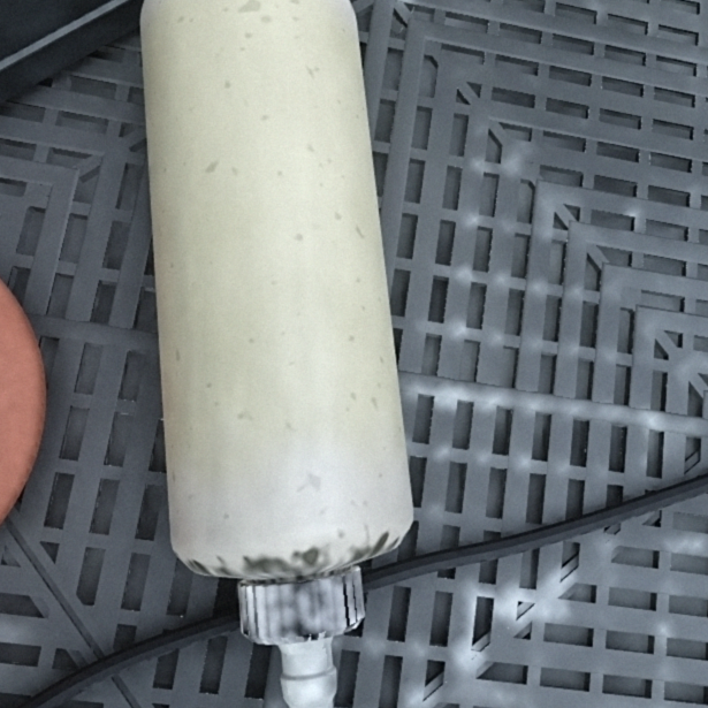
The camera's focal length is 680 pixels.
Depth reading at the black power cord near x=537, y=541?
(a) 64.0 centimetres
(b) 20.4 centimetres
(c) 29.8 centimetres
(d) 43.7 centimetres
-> (b)
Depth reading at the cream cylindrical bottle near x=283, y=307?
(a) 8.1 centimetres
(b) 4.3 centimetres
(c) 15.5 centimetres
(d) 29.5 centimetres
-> (c)
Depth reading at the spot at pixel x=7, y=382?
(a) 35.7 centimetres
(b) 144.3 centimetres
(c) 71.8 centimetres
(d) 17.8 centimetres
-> (d)
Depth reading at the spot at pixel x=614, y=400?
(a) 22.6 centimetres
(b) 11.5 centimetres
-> (a)
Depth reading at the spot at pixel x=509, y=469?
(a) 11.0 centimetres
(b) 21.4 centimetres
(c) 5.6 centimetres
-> (b)
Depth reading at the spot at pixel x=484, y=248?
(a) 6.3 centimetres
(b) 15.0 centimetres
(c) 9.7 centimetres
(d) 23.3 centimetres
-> (d)
